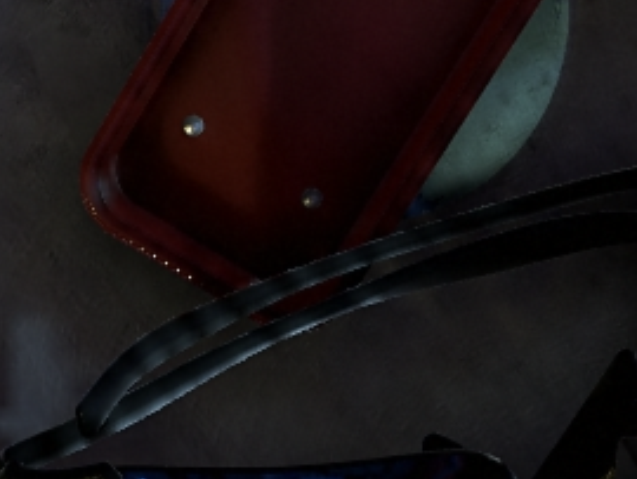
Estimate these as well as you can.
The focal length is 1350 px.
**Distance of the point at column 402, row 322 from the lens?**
26.2 cm

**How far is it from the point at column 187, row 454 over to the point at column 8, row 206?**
5.5 cm

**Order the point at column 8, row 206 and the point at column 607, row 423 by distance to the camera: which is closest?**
The point at column 607, row 423

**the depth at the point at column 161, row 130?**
23.7 cm

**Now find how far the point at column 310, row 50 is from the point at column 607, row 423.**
8.4 cm

